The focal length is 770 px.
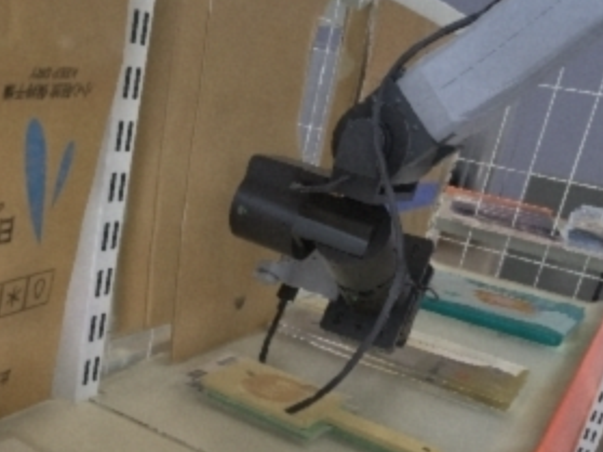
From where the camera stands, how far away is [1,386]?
455mm

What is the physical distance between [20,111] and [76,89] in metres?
0.039

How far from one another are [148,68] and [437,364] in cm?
39.8

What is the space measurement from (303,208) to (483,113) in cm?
13.6

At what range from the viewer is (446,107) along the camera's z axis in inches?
21.00

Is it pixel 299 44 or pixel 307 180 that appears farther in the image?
pixel 299 44

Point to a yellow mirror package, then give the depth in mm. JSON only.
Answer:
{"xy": [452, 351], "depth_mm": 721}

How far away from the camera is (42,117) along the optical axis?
1.334ft

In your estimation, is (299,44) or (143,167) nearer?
(143,167)

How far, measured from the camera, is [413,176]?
58.5 centimetres

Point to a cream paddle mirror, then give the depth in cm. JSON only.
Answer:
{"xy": [264, 388], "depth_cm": 59.2}

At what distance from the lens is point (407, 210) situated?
1180 mm

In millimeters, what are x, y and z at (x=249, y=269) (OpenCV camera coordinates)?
(-50, 42, 739)

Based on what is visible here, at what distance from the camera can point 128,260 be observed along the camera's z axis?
557mm

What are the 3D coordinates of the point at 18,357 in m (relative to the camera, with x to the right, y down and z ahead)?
(-0.177, 0.082, 0.462)

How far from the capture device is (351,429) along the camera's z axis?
22.16 inches

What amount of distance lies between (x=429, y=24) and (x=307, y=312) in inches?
17.67

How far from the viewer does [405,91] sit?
544 millimetres
